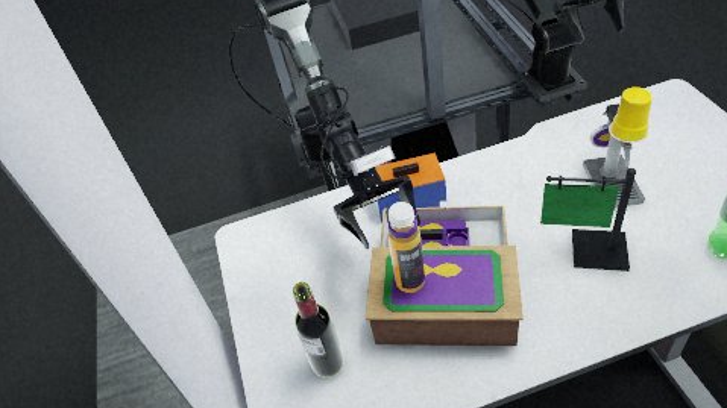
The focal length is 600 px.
Need the closer of the orange juice bottle at (412, 255) and point (721, 116) to the camera.
The orange juice bottle at (412, 255)
What's the straight distance from the yellow cup at (635, 100) over to the purple green panel at (474, 275), in cm?
About 43.3 cm
depth of the wooden box at (495, 329)
In cm, please.
About 103.2 cm
In this picture, how far from the camera is the sign at (582, 202), in cm?
About 108.1 cm
Distance, the orange juice bottle at (412, 255) to the dark wine bottle at (322, 332), in cm?
About 19.1 cm
What depth would a depth sensor at the camera report for point (557, 144), in cm?
About 139.8 cm
